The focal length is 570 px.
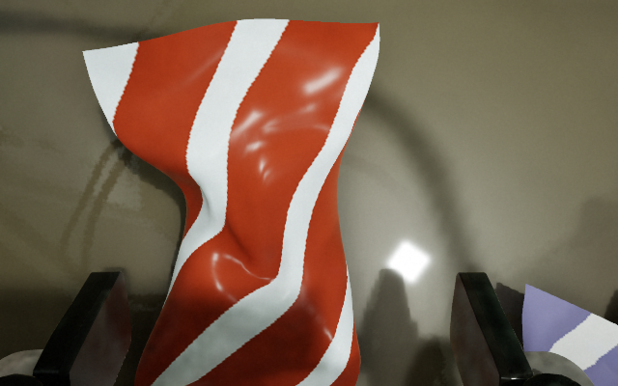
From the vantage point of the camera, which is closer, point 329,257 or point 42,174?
point 329,257

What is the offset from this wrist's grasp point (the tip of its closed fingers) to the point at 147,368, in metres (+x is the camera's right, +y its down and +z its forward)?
(-0.041, 0.026, 0.007)

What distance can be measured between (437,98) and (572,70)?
0.048 m

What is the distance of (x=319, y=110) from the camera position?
14.6 centimetres

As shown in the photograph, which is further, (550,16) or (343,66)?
(550,16)

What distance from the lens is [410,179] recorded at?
19.3 centimetres

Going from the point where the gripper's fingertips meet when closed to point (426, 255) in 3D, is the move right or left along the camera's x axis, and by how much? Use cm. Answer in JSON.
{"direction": "right", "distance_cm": 4.4}

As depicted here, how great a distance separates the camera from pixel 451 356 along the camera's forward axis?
0.187 metres

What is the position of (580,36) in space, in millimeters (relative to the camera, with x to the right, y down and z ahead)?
(95, -55, 201)

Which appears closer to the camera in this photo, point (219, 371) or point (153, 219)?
point (219, 371)

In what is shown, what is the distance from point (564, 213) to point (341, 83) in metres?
0.098

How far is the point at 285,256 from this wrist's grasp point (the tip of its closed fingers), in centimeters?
0.7

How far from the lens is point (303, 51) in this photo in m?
0.145

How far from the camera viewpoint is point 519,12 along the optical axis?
0.660ft

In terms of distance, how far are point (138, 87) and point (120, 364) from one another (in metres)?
0.068

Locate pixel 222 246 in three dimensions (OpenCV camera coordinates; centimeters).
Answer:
(-2.3, 1.4, 15.2)

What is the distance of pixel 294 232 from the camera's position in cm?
15.2

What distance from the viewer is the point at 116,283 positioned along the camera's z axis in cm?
13.6

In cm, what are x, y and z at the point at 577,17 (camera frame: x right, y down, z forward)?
(9.4, -6.1, 20.2)

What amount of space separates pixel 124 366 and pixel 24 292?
0.131 feet

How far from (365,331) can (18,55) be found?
0.148 meters

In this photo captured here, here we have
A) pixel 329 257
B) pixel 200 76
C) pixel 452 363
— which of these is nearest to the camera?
pixel 200 76

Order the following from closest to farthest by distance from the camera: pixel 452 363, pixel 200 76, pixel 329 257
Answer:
1. pixel 200 76
2. pixel 329 257
3. pixel 452 363

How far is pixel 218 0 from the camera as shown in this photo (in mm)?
198

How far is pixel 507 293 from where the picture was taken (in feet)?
0.623

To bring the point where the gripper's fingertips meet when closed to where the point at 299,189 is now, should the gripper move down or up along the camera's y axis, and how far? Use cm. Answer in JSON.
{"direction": "up", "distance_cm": 2.4}

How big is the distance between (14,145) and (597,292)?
0.200 metres
